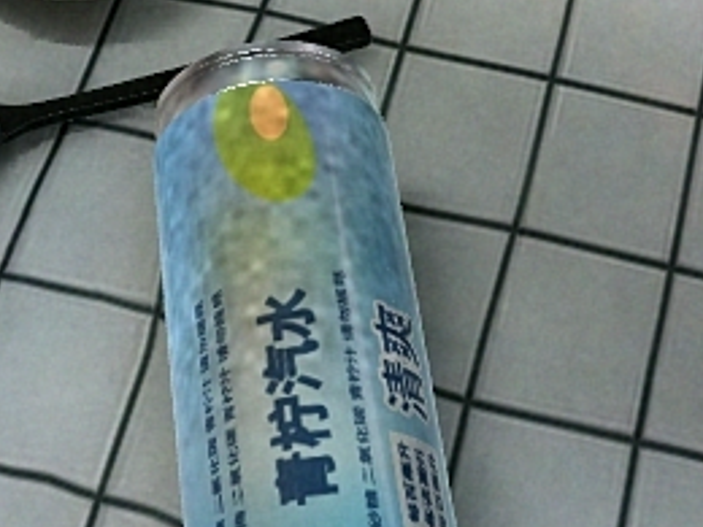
From the lens, the spot at (104,490) is about 361 mm away.
Taking depth into account, the light blue drink can at (271,125) and the spot at (498,187) are 81 mm apart.
Checking the spot at (498,187) against the light blue drink can at (271,125), the one with less depth is the light blue drink can at (271,125).
In terms of distance to the camera, between the spot at (150,163) and the spot at (298,398) the larger belongs to the spot at (150,163).
From the lens, the spot at (558,431) is about 376 mm away.
